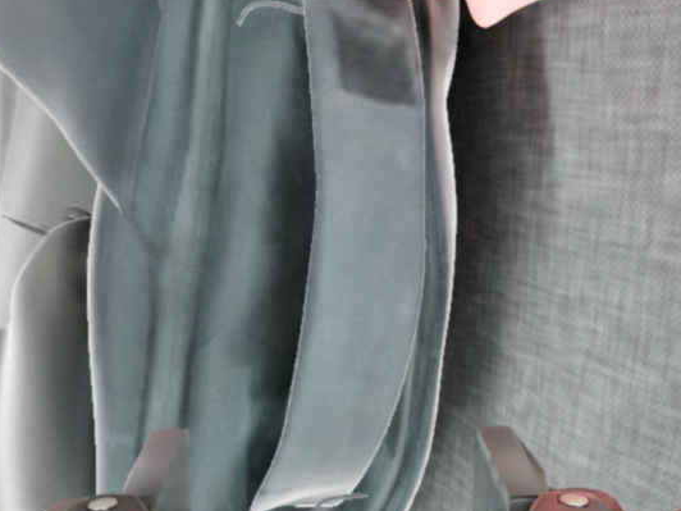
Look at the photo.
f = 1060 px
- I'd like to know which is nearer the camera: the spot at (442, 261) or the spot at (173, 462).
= spot at (173, 462)
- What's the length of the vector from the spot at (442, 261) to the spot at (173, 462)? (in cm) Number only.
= 14.8
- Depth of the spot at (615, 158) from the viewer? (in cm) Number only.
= 29.6
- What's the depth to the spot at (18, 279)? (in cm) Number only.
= 35.8
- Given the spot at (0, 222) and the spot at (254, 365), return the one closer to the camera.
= spot at (254, 365)
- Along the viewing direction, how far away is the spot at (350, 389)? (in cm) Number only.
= 28.0
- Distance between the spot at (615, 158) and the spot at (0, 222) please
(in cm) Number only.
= 38.5
